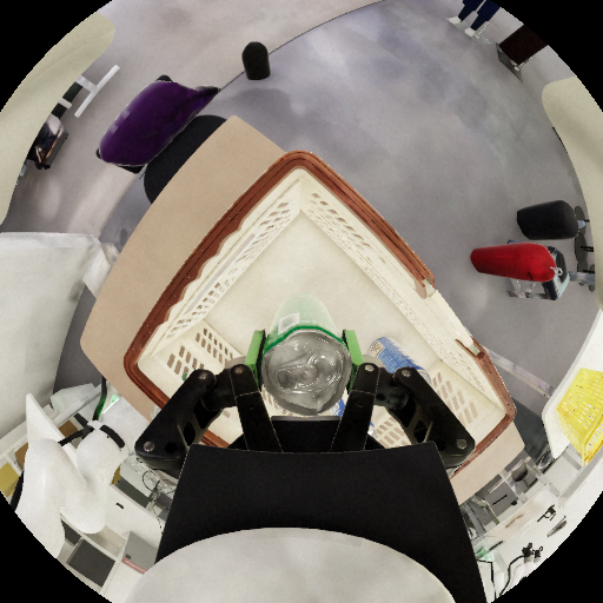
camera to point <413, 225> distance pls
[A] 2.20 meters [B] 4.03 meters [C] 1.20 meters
[C] 1.20 meters
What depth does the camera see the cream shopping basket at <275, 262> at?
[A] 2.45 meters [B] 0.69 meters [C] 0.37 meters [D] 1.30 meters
[C] 0.37 meters
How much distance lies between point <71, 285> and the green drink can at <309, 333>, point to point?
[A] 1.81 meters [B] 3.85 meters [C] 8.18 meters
[A] 1.81 meters
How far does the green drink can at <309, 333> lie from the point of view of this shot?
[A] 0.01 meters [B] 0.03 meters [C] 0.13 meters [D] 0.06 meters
[C] 0.13 meters
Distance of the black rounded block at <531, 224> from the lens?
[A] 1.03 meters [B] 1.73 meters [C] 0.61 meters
[A] 1.03 meters
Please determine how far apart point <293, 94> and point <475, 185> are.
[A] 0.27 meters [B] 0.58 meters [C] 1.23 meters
[C] 1.23 meters
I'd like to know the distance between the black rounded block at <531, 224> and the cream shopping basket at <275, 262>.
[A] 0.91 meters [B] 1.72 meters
[B] 1.72 meters
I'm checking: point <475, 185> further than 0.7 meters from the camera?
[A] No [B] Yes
[B] Yes
